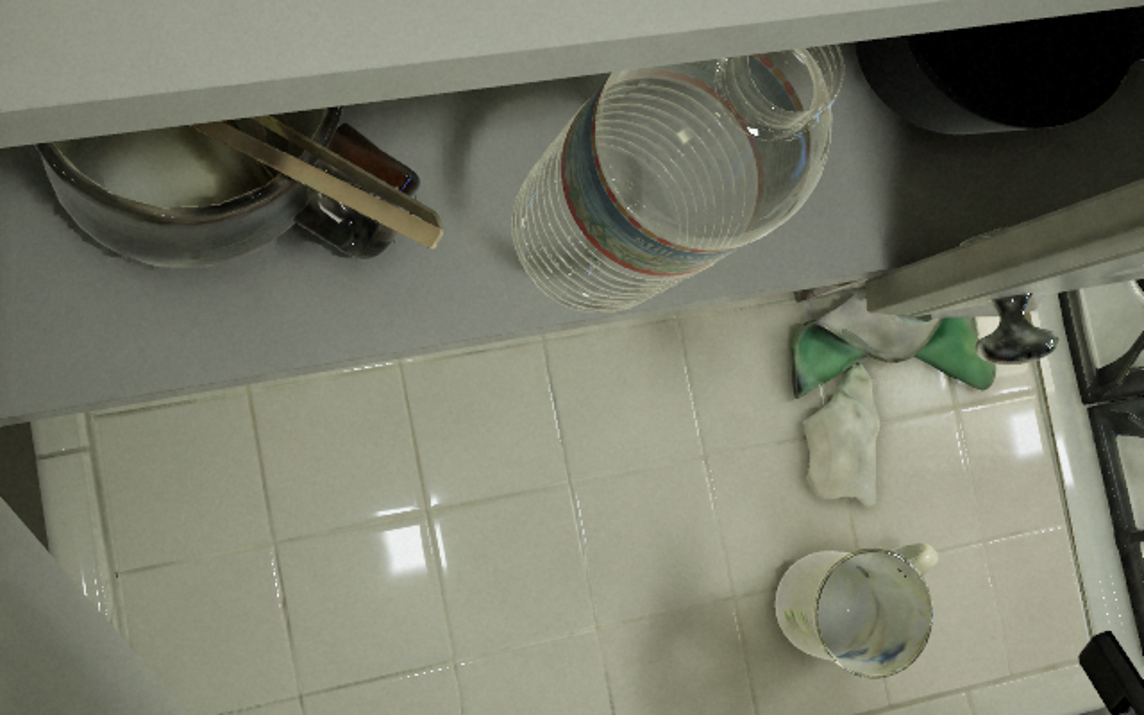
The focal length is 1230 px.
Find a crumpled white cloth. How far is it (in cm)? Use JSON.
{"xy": [841, 445], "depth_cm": 95.8}
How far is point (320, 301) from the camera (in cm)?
43.8
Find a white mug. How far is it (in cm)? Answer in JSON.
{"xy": [841, 614], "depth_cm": 96.7}
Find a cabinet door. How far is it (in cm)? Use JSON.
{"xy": [1014, 263], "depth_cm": 40.5}
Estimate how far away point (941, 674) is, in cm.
98.8
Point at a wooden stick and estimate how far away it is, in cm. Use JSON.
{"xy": [394, 220], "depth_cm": 31.8}
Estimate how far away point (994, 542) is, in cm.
101.1
